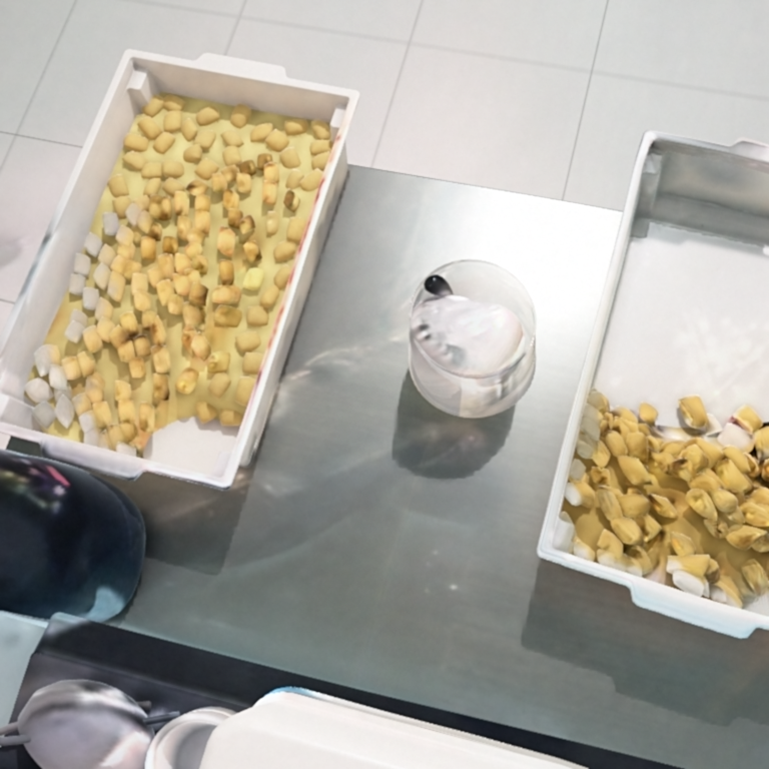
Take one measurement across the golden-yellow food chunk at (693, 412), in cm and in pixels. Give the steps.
Physical size ≈ 3.8 cm
Edge pixels: (688, 395), (699, 428)
Size in the image = sqrt((699 - 688)^2 + (428 - 395)^2) = 35 px
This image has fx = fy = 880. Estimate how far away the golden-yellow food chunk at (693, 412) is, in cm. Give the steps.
Distance = focal length * physical size / size in the image = 880 * 3.8 / 35 = 95.5 cm
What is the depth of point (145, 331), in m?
1.01
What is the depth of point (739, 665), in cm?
87.6
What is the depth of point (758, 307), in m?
0.99
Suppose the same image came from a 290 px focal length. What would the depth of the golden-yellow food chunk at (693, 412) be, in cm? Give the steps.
Distance = focal length * physical size / size in the image = 290 * 3.8 / 35 = 31.5 cm
